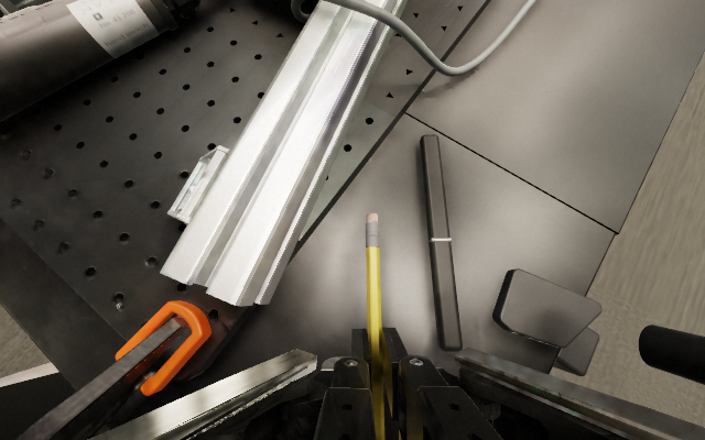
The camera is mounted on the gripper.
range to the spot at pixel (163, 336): 5 inches
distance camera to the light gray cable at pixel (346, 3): 5 inches
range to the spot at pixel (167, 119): 7 inches
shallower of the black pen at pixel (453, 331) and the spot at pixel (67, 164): the black pen at pixel (453, 331)
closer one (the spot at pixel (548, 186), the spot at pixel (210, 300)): the spot at pixel (210, 300)
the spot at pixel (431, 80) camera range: 8 inches
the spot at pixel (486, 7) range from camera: 9 inches
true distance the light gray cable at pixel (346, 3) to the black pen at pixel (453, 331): 7 inches
